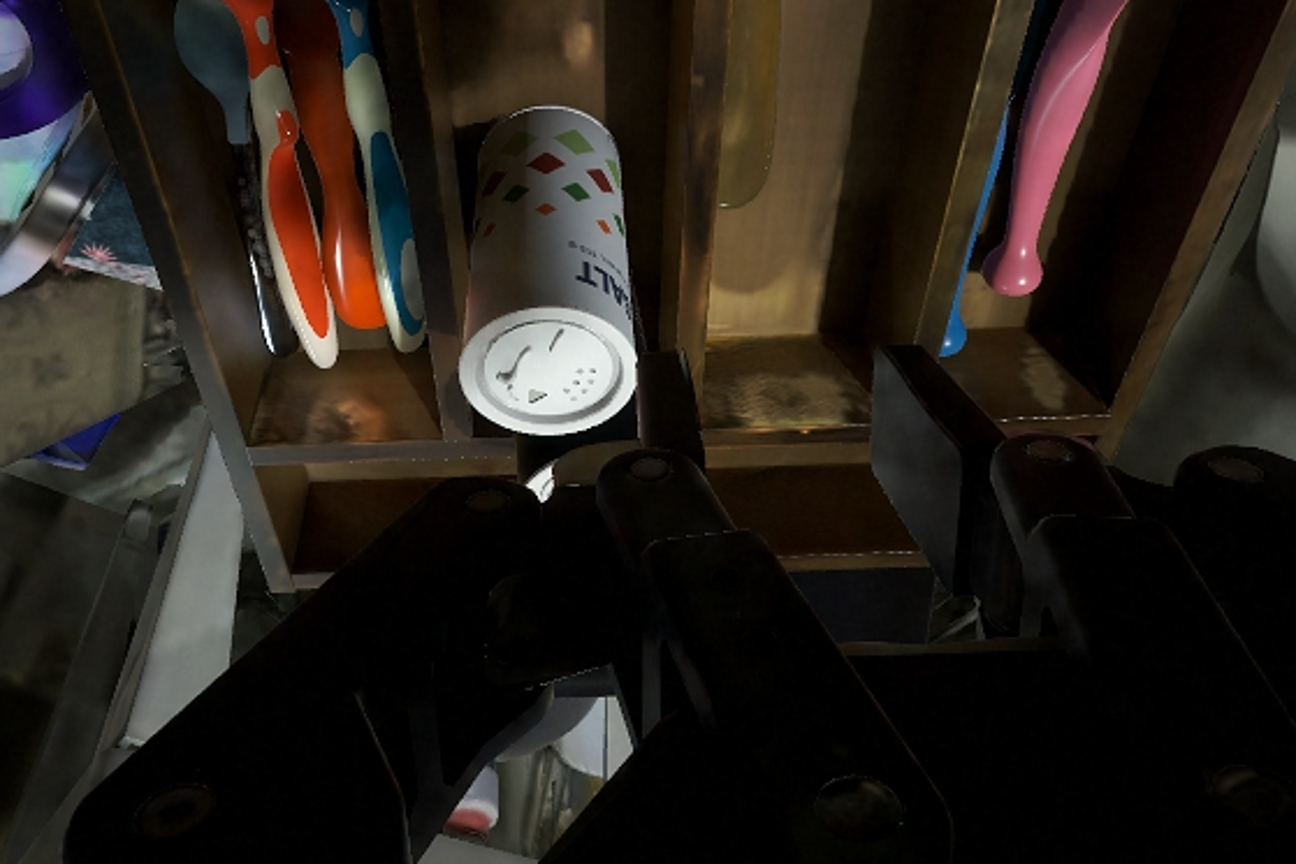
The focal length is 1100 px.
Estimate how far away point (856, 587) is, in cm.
46.2
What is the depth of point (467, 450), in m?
0.344
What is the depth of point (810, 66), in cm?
30.6
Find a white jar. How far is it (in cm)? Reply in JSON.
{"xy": [562, 258], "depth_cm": 26.0}
